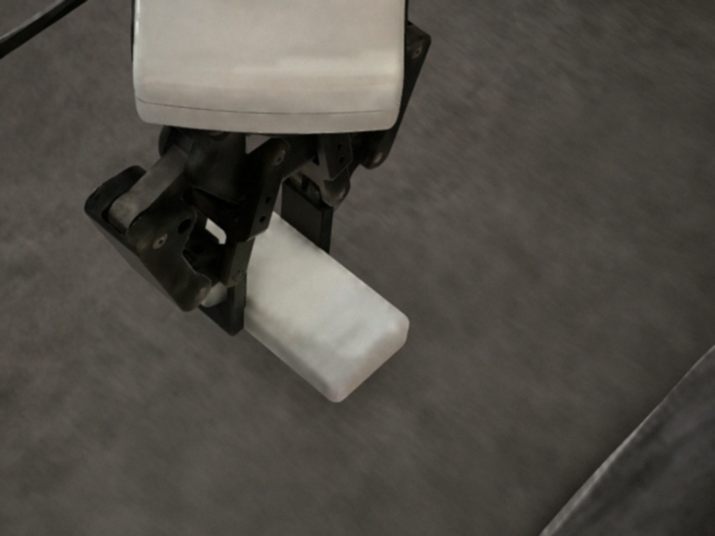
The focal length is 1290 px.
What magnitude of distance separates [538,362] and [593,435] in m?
0.040

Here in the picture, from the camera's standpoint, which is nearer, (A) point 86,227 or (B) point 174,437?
(B) point 174,437

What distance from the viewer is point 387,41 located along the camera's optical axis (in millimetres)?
303

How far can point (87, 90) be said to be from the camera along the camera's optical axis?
61.5 centimetres

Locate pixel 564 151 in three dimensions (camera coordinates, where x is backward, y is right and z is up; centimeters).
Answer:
(-60.8, 9.8, 5.5)

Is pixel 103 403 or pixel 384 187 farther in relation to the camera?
pixel 384 187

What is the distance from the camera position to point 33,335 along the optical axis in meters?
0.548

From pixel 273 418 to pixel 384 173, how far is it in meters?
0.135

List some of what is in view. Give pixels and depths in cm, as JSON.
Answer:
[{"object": "white box", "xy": [313, 328], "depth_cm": 47.9}]

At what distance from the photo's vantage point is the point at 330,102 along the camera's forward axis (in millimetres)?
300

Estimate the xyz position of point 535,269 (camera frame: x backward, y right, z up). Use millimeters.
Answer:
(-571, 79, -1)

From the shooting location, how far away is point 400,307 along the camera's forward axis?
0.555m

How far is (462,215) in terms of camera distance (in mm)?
584

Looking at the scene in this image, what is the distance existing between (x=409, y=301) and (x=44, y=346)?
156 mm

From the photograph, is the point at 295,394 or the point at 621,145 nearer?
the point at 295,394

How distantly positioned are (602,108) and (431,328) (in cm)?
15.1

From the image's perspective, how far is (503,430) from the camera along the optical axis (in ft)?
1.704

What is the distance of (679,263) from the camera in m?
0.577
